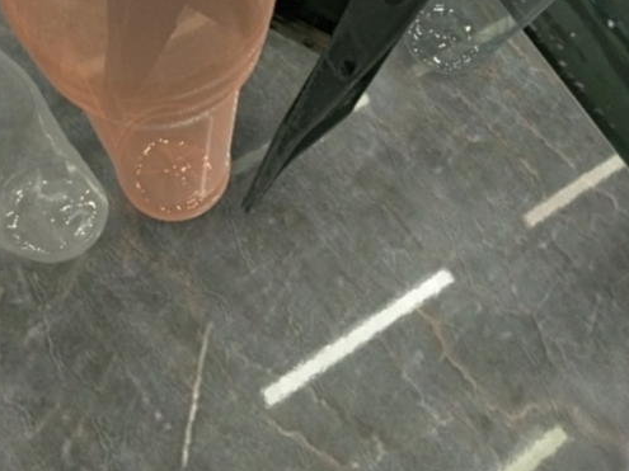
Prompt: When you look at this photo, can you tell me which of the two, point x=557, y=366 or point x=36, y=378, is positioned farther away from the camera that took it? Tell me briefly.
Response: It's point x=557, y=366.

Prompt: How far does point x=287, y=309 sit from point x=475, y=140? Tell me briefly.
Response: About 6.5 inches apart.

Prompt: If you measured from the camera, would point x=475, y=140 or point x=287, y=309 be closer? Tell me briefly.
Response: Closer: point x=287, y=309

